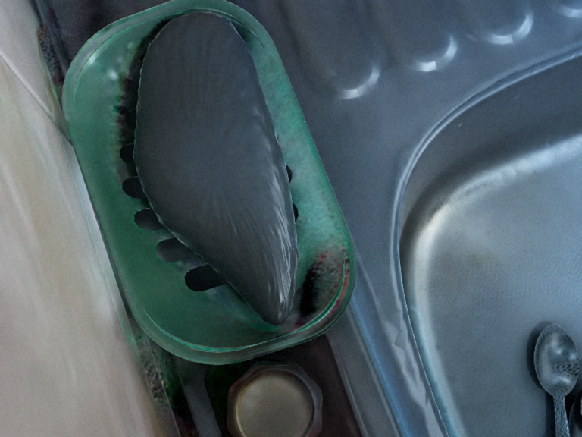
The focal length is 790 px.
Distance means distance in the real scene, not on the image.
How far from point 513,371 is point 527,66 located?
18.3cm

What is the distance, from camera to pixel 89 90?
329 mm

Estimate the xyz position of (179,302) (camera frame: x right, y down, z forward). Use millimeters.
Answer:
(-44, 33, 315)

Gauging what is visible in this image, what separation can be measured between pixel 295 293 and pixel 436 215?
0.192 metres

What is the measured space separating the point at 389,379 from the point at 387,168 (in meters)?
0.103

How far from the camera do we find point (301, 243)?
0.325 meters

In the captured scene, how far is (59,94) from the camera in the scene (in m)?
0.353

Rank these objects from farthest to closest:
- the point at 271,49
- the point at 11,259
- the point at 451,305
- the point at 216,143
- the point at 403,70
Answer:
the point at 451,305 → the point at 403,70 → the point at 271,49 → the point at 216,143 → the point at 11,259

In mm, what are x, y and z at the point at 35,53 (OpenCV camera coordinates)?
(-108, -70, 335)

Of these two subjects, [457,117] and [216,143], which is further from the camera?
[457,117]

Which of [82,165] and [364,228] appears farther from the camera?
[364,228]

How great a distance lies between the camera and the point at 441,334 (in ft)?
1.557

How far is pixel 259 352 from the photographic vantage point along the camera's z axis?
0.298 meters

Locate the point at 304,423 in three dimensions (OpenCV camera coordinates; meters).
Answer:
(0.005, 0.073, 0.283)

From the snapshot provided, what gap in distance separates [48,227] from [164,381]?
115 millimetres

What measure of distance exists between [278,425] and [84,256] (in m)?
0.092

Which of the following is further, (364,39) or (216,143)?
(364,39)

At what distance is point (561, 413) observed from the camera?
0.459 metres

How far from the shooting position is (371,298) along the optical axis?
372mm

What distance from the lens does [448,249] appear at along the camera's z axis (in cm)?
48.7

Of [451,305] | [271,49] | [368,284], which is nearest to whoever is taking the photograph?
[271,49]

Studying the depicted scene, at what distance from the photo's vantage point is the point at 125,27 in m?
0.331

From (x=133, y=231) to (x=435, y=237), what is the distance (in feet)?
0.751
